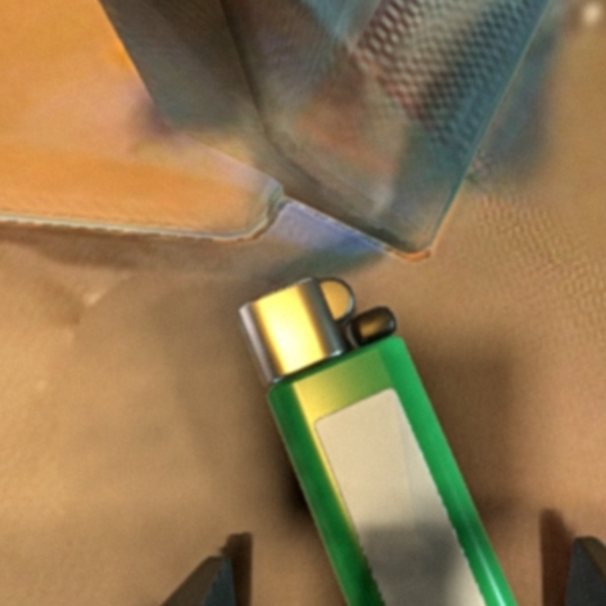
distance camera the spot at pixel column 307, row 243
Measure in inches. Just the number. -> 4.7
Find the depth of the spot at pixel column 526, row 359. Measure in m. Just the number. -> 0.115
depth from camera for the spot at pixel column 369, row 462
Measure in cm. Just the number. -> 10.1
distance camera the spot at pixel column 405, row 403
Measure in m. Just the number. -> 0.103
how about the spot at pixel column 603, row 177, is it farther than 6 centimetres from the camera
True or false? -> True.
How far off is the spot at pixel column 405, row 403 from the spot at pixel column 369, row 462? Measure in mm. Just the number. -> 10
